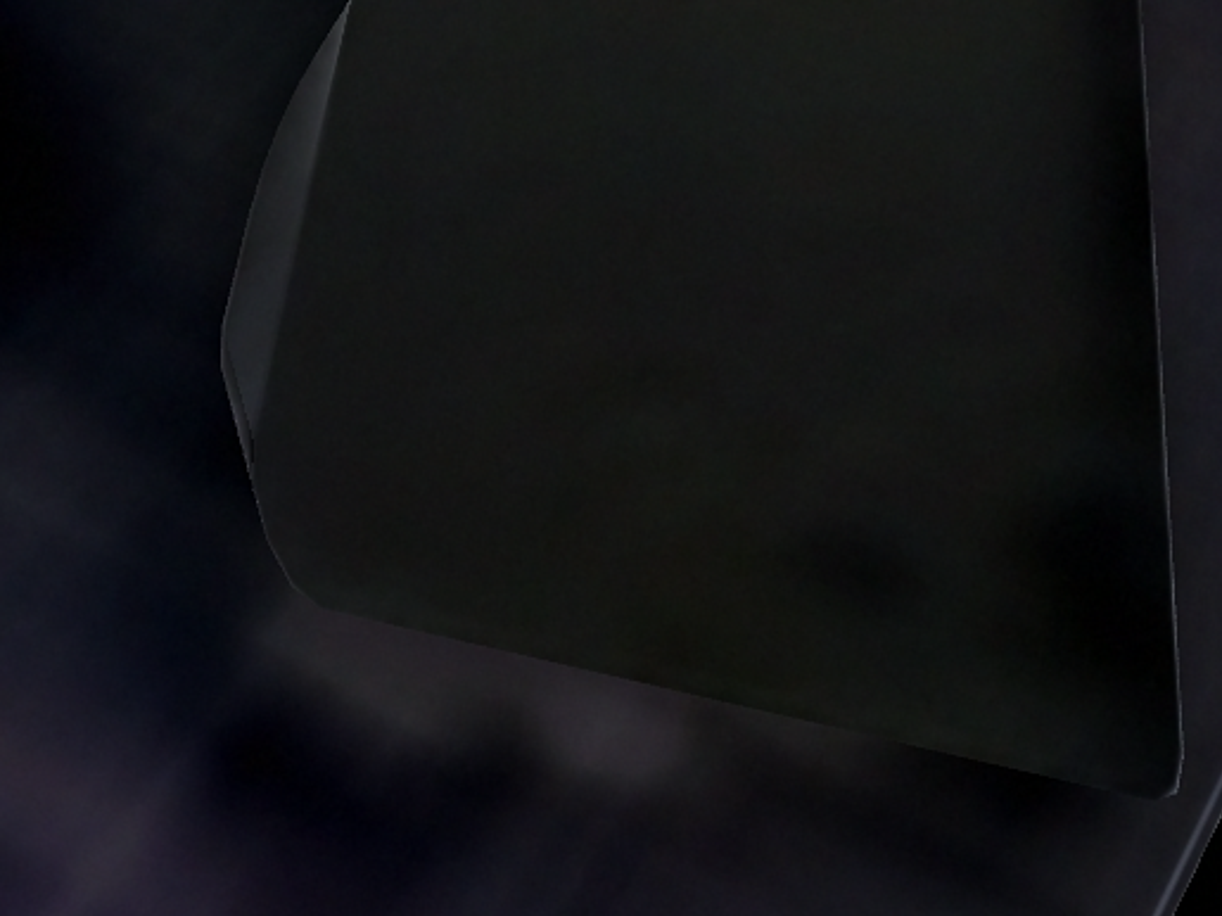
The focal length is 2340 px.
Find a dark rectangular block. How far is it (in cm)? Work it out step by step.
Location: (618, 62)
Edge pixels: (332, 29), (1152, 219)
Size in pixels = sqrt((1152 - 332)^2 + (219 - 29)^2) = 842 px
Real size: about 8.0 cm
Distance from the camera = focal length * real size / size in pixels = 2340 * 8.0 / 842 = 22.2 cm
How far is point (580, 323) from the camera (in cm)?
20.7
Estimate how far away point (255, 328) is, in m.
0.21
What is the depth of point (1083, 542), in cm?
19.5
